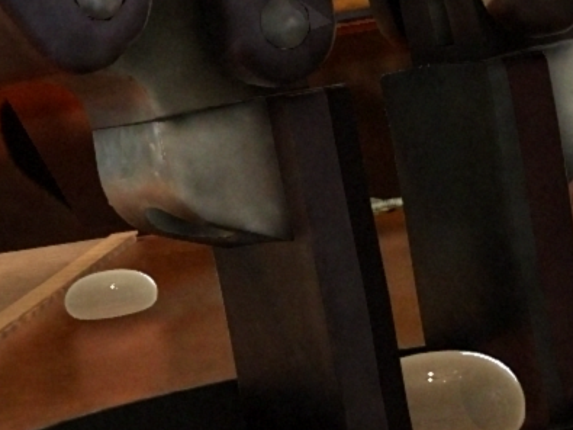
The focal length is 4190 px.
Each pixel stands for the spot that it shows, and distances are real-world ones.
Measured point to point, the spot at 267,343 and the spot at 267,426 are 0.9 centimetres apart.
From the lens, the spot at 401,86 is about 42.4 centimetres away.
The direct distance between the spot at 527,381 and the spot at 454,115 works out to 2.7 centimetres.
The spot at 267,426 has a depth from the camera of 41.4 centimetres.
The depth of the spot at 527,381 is 41.3 centimetres.
